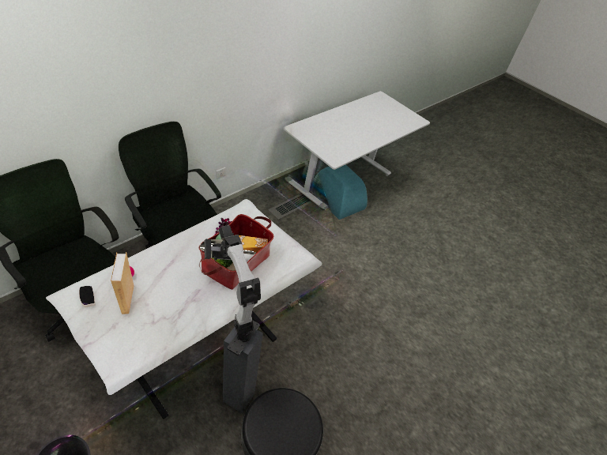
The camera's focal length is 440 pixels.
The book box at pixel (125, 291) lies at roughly 2.12 metres from the camera.
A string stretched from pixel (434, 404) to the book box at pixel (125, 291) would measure 2.03 metres.
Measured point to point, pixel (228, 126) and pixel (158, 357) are 1.90 metres apart.
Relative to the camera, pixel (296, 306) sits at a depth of 3.25 metres.
